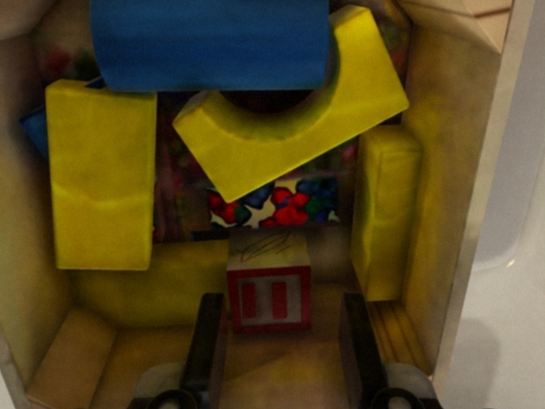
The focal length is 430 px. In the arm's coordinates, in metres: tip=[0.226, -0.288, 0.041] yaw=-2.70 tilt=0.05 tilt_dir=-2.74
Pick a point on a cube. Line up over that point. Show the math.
Cube: pixel (264, 276)
Spot straight below the gripper: (280, 287)
Offset right in the picture ≈ -0.005 m
Offset up in the picture ≈ 0.005 m
Picture right, in the arm's axes = (cos(yaw), sin(yaw)) = (cos(-2.70), sin(-2.70)) = (-0.904, -0.427)
Picture up, in the arm's axes = (-sin(yaw), cos(yaw)) = (0.427, -0.904)
Move = offset right * picture right + offset up * picture up = -0.005 * (-0.904, -0.427) + 0.005 * (0.427, -0.904) = (0.007, -0.002) m
Goal = tip + move = (0.226, -0.288) + (0.007, -0.002) = (0.233, -0.290) m
Distance to move = sqrt(0.007^2 + (-0.002)^2) = 0.007 m
Lined up before moving (within 0.02 m)? 0.007 < 0.02, so yes
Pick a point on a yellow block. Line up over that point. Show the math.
Yellow block: pixel (119, 232)
Spot straight below the gripper: (280, 287)
Offset right in the picture ≈ -0.052 m
Offset up in the picture ≈ 0.026 m
Picture right, in the arm's axes = (cos(yaw), sin(yaw)) = (cos(-2.70), sin(-2.70)) = (-0.904, -0.427)
Picture up, in the arm's axes = (-sin(yaw), cos(yaw)) = (0.427, -0.904)
Move = offset right * picture right + offset up * picture up = -0.052 * (-0.904, -0.427) + 0.026 * (0.427, -0.904) = (0.058, -0.001) m
Goal = tip + move = (0.226, -0.288) + (0.058, -0.001) = (0.284, -0.289) m
Distance to move = sqrt(0.058^2 + (-0.001)^2) = 0.058 m
Lined up before moving (within 0.02 m)? 0.058 >= 0.02, so no
